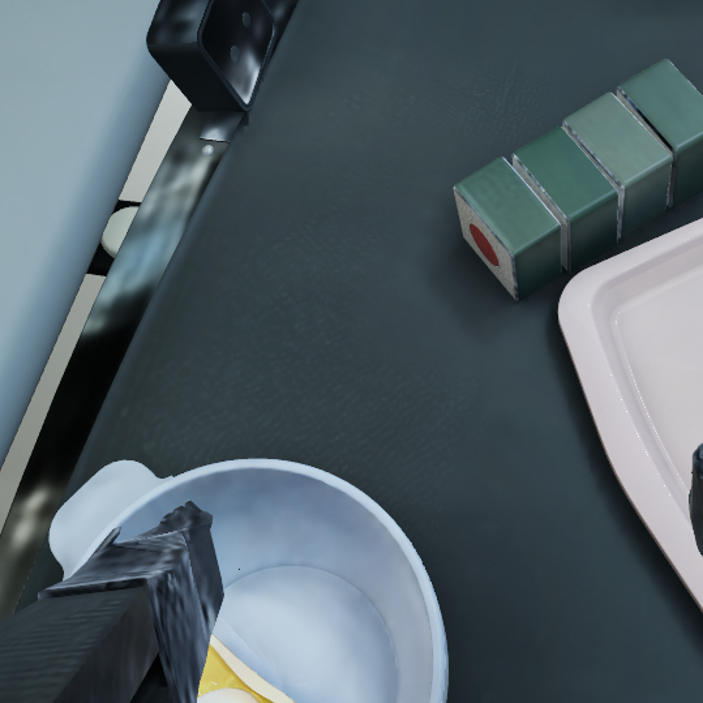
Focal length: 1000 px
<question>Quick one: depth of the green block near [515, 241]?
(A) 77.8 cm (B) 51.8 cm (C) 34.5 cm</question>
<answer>(C) 34.5 cm</answer>
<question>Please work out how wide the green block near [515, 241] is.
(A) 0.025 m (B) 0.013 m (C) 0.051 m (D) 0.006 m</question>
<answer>(C) 0.051 m</answer>
